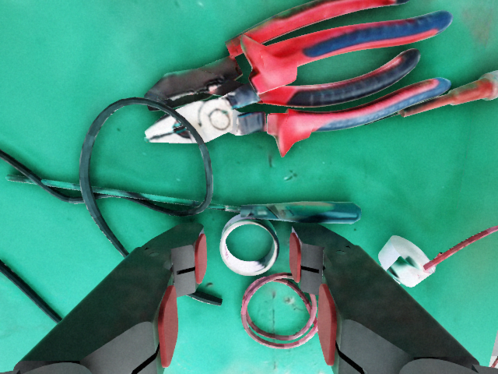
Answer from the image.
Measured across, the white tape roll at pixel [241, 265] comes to 2 inches.
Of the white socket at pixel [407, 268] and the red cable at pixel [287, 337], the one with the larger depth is the red cable.
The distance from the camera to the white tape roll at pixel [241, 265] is 9 inches.
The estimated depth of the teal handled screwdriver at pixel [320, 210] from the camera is 8 inches.
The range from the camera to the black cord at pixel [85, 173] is 8 inches.
